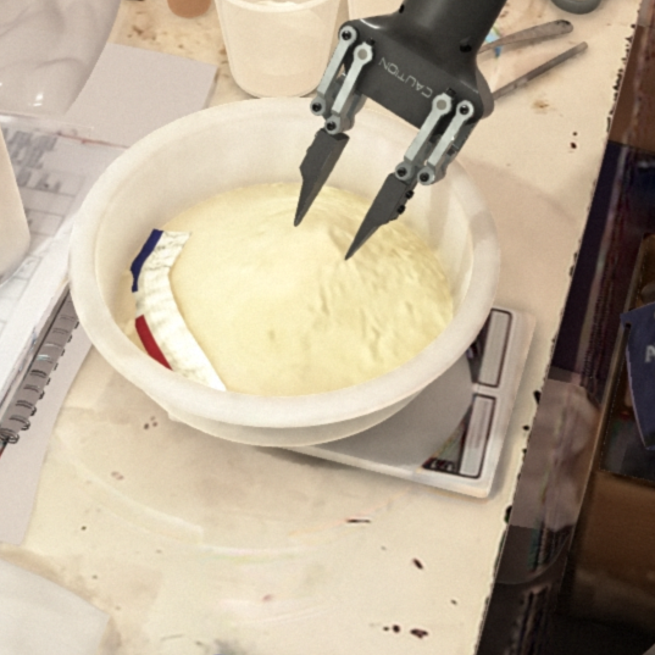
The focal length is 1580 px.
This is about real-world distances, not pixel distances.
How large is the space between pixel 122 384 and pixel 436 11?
36.2 centimetres

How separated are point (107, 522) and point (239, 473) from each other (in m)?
0.089

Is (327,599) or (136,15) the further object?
(136,15)

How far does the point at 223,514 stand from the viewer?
99.4cm

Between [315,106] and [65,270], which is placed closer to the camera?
[315,106]

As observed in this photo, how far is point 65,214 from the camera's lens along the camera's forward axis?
1.130 meters

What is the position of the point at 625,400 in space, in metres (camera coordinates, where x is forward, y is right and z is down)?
(1.979, 0.373, 0.092)

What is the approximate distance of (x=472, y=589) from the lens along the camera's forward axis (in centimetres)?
96.2

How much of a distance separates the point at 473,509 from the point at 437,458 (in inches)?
1.56

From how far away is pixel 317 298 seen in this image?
3.145ft

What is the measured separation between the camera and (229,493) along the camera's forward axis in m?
1.004

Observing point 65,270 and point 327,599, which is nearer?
point 327,599

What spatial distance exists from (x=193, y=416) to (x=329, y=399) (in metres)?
0.092

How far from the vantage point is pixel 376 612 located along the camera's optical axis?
37.45 inches

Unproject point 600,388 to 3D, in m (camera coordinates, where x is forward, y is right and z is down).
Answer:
(2.031, 0.351, 0.078)

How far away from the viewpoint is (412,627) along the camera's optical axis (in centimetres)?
94.5

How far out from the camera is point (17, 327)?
1.064m
